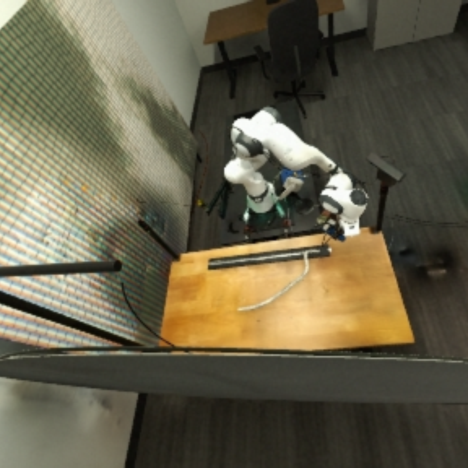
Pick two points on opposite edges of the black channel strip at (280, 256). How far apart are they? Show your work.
Physical size ≈ 68.5 cm
Edges: (208, 265), (331, 250)
Size in pixels = √((331 - 208)² + (265 - 250)²) = 124 px
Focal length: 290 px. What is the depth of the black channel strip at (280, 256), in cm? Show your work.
Distance from the camera = focal length · physical size / size in pixels = 290 · 68.5 / 124 = 160.2 cm
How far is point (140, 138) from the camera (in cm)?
216.2
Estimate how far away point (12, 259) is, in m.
1.132
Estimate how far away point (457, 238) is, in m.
2.196
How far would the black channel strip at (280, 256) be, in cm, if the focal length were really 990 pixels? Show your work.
Distance from the camera = focal length · physical size / size in pixels = 990 · 68.5 / 124 = 546.9 cm
